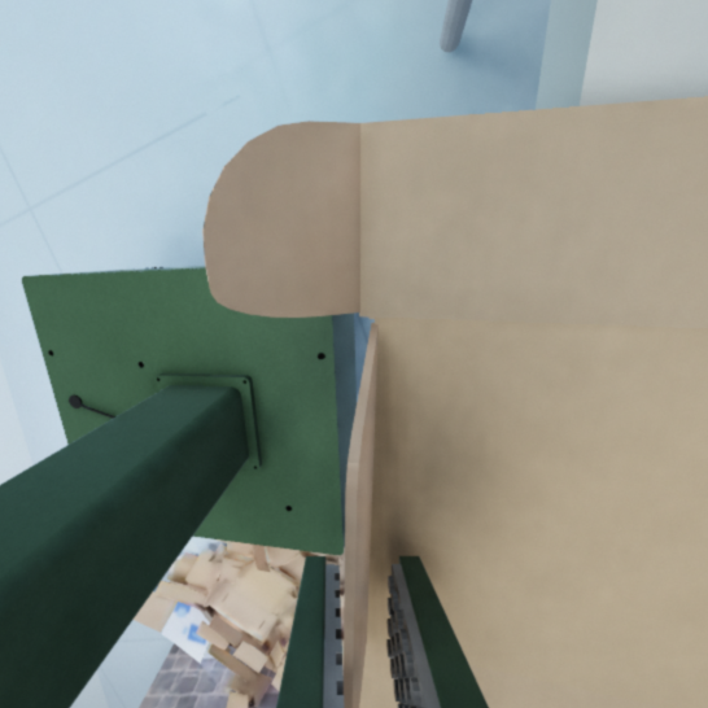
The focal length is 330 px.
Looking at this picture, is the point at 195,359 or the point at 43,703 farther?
the point at 195,359

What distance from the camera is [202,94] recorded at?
70.9 centimetres

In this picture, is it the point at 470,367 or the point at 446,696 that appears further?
the point at 470,367

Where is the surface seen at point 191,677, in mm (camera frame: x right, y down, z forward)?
(-582, 1132, 1155)

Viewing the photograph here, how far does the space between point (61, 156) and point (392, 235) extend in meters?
1.18

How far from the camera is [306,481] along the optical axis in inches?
23.31

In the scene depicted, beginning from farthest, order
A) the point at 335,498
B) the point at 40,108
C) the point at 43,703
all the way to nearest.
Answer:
the point at 40,108 > the point at 335,498 > the point at 43,703

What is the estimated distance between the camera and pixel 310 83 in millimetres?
683

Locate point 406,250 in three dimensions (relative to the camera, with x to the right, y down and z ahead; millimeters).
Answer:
(10, -21, 64)

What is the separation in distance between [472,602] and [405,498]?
35 millimetres

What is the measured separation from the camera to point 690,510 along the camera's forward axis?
3.00 inches

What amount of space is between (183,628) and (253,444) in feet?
3.51

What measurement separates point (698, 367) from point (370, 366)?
0.06 metres

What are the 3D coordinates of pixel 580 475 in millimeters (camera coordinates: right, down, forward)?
(49, 26, 77)

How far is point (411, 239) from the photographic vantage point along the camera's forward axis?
6.3 centimetres

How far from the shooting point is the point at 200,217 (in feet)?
2.61

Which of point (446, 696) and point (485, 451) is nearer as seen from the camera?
point (446, 696)

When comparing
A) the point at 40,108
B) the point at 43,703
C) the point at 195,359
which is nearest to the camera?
the point at 43,703

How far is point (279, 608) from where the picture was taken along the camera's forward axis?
3.471 ft

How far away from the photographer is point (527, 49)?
633 millimetres

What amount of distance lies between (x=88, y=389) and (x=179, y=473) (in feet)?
1.22

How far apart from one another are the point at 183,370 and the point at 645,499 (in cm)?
60.2

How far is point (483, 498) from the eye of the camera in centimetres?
8.2
